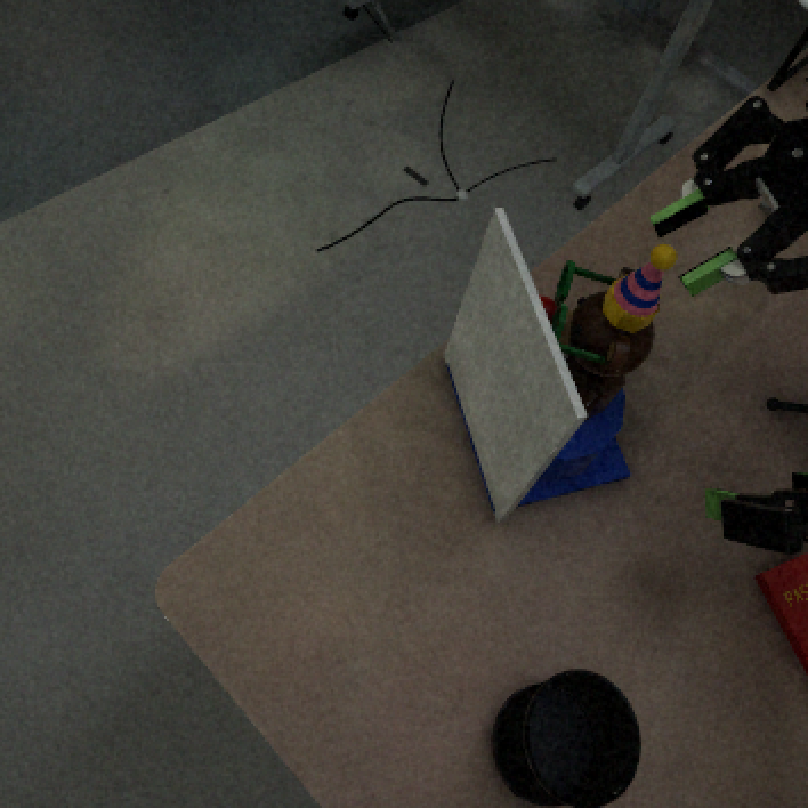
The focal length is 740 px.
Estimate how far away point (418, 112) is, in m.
2.126
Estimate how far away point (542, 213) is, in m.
2.020
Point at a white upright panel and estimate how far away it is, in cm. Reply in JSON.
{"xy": [546, 411], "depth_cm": 50.6}
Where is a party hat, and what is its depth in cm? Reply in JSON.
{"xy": [637, 306], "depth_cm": 52.4}
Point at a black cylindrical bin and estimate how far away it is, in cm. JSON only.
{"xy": [562, 720], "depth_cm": 57.0}
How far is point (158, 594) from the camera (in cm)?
56.3
